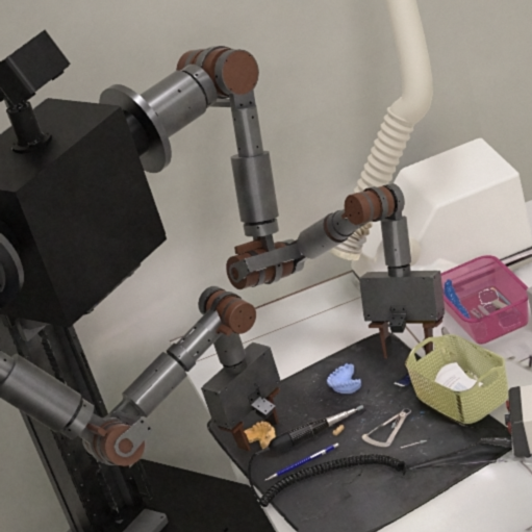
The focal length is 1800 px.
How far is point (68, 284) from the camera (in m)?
3.091
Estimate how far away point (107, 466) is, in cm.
369.3
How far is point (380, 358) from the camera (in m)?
3.408
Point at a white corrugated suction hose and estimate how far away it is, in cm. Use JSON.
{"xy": [383, 148], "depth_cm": 336.8}
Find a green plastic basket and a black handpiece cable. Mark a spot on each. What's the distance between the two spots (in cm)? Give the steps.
Green plastic basket: pixel (449, 353), depth ~ 329.2 cm
Black handpiece cable: pixel (333, 466), depth ~ 317.0 cm
Offset in the image plane ~ 28.9 cm
Depth offset = 329.2 - 317.0 = 12.2 cm
Distance = sqrt(offset in the image plane**2 + depth offset**2) = sqrt(28.9**2 + 12.2**2) = 31.4 cm
